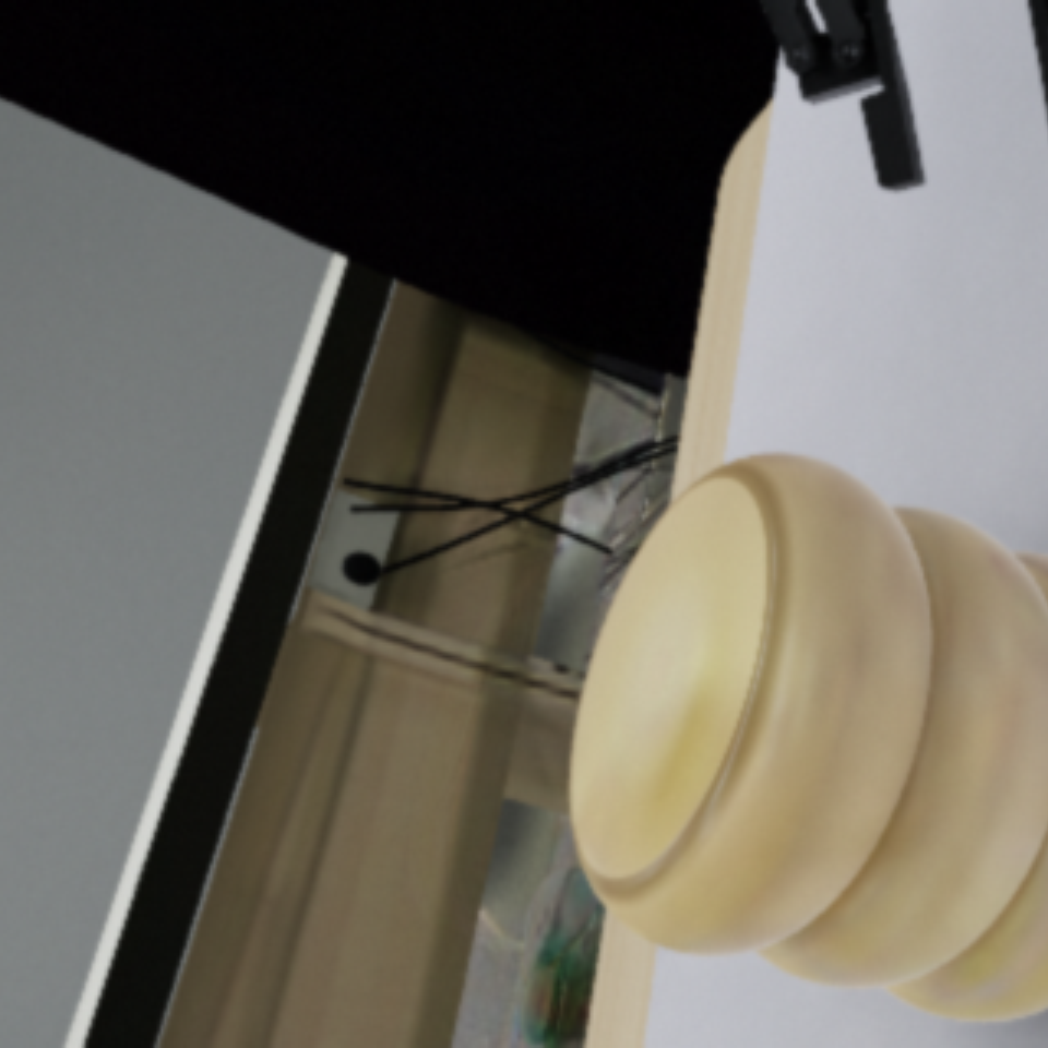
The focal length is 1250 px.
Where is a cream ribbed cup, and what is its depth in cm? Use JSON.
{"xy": [731, 758], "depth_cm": 21.6}
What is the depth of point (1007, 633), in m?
0.232
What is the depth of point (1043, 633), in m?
0.237
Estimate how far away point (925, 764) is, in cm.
22.3
